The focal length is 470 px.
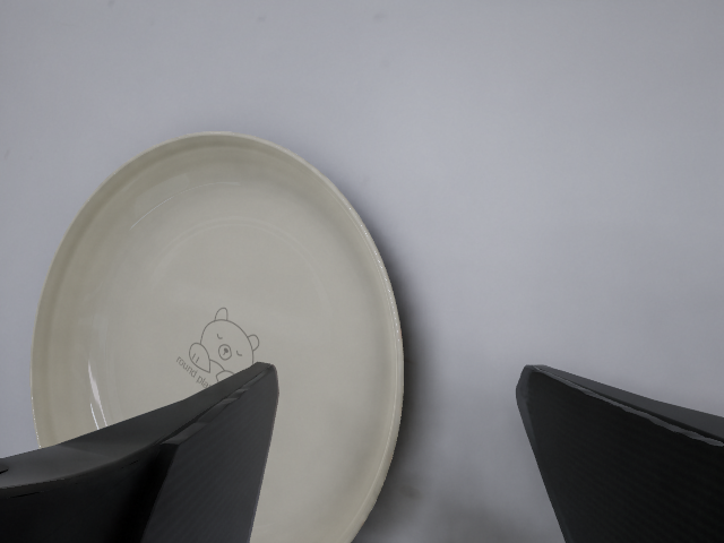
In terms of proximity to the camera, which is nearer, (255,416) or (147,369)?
(255,416)

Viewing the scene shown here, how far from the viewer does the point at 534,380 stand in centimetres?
10.6

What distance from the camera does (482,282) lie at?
0.184m

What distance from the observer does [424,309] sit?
0.630 feet

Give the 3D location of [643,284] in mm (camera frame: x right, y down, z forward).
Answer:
(96, 4, 162)

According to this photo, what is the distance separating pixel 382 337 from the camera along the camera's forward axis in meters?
0.186

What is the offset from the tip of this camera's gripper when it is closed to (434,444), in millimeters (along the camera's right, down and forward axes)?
(19, 48, 74)

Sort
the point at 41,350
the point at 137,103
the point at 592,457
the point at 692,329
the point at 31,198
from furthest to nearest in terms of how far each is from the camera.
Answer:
the point at 31,198 > the point at 137,103 > the point at 41,350 > the point at 692,329 > the point at 592,457

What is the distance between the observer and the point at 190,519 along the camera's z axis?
0.060m

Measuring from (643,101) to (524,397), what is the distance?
0.399 feet

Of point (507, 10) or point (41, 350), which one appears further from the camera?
point (41, 350)

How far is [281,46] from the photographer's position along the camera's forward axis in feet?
0.763

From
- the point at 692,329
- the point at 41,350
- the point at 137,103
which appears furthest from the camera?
the point at 137,103

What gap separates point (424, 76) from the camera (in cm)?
20.1

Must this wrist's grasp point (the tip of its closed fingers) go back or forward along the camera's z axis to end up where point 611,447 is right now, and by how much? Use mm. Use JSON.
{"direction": "back", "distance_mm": 34}

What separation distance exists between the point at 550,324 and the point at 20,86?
35.9 cm

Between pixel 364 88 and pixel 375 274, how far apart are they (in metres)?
0.088

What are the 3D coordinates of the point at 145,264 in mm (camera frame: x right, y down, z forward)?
(-114, -4, 249)

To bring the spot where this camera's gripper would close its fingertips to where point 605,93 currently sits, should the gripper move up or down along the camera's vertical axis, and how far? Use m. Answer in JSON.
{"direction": "up", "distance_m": 0.084}

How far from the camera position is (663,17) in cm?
16.7

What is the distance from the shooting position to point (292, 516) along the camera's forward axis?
0.200 metres

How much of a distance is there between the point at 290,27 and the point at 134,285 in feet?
0.507

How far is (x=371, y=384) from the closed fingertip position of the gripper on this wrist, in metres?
0.083

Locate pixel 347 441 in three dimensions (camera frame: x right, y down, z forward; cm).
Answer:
(-0.6, 7.0, 19.3)

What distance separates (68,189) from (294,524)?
0.234m

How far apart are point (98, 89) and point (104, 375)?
169 mm
